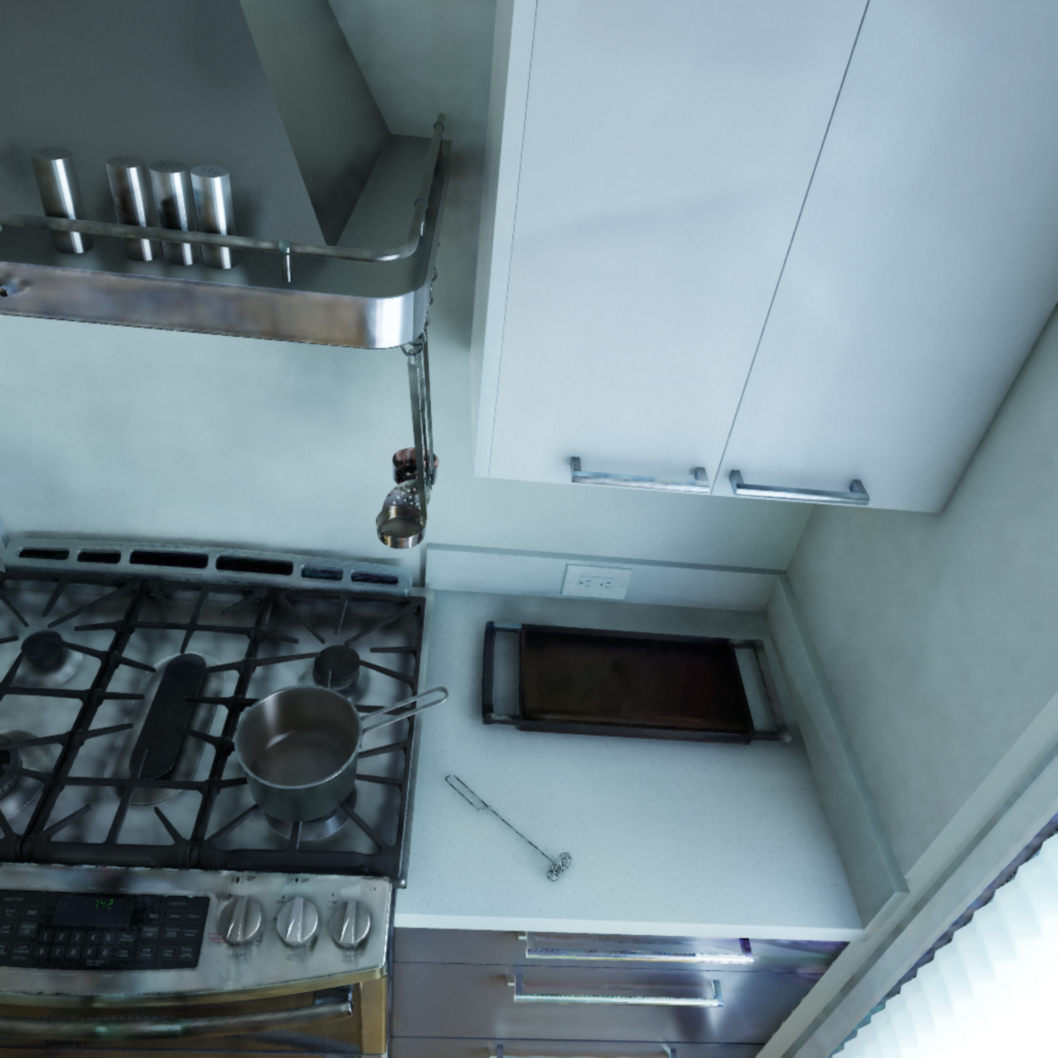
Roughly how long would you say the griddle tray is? 1.7 feet
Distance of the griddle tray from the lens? 4.8 feet
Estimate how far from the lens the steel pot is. 4.2 feet
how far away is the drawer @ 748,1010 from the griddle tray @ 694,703 1.8 feet
